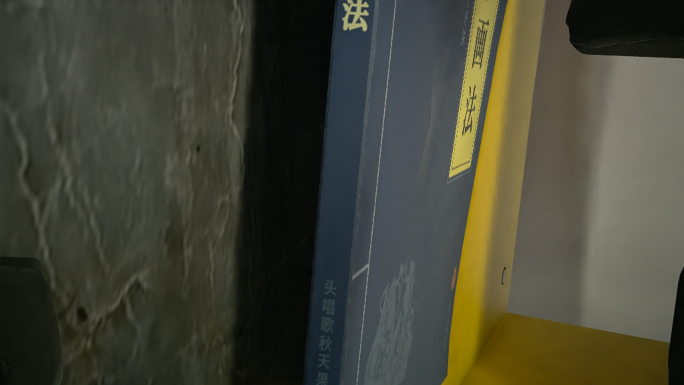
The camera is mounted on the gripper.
Which object, the surface at (346, 209) or the surface at (276, 138), has more distance to the camera? Answer in JSON. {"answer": "surface at (276, 138)"}
Work out how far the surface at (340, 182) is from the surface at (160, 165). (in centimeters) Answer in JSON. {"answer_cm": 3.0}
Is the surface at (340, 182) farther from the camera than the surface at (592, 369)? Answer in JSON. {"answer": false}
Please estimate how far the surface at (346, 209) lies from the surface at (69, 279). (in centimeters) Answer in JSON. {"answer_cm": 4.5}
Depth check: is the surface at (69, 279) in front of the surface at (235, 5) from the camera's point of view? Answer in JSON. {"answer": true}
